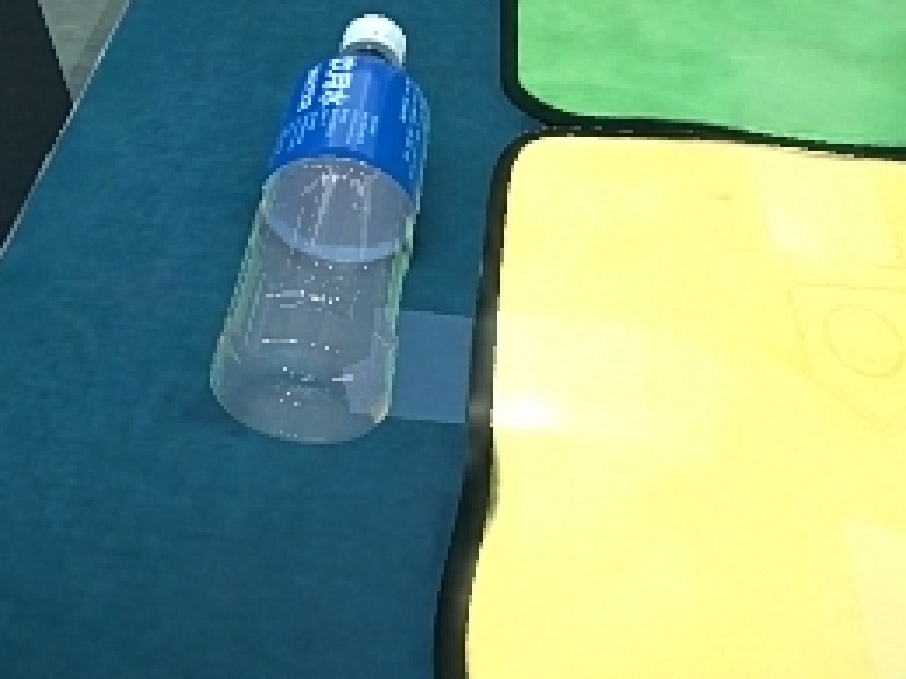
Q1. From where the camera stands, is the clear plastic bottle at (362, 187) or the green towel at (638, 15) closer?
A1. The clear plastic bottle is closer to the camera.

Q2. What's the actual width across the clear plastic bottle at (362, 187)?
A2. I'd say 0.060 meters.

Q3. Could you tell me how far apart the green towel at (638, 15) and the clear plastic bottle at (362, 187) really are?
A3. Close to 0.247 meters.

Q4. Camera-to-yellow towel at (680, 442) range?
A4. I'd estimate 0.327 meters.

